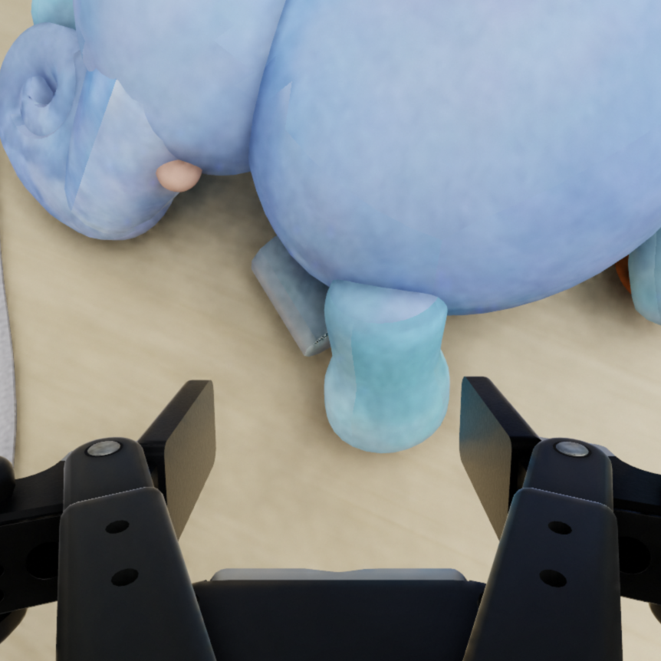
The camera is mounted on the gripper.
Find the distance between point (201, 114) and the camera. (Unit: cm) Its depth is about 13.6 centimeters.
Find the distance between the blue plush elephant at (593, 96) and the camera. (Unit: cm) Its depth is about 10.9 centimeters.
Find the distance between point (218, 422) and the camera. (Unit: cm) Its depth is about 20.6 centimeters.
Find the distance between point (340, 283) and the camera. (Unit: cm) Its depth is about 15.0 centimeters.
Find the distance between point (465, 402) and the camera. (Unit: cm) Its depth is about 12.8 centimeters.
